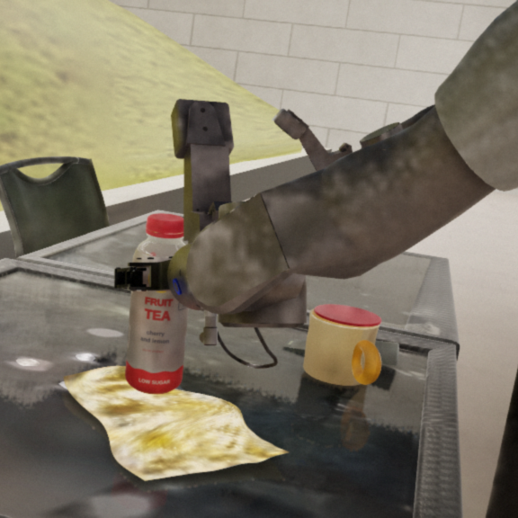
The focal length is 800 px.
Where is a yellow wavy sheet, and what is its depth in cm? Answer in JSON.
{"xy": [190, 426], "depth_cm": 82.2}
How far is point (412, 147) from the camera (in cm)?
44.7
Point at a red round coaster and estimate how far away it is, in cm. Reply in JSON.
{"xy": [361, 316], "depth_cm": 106.3}
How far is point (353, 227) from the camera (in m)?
0.460
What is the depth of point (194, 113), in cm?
64.9
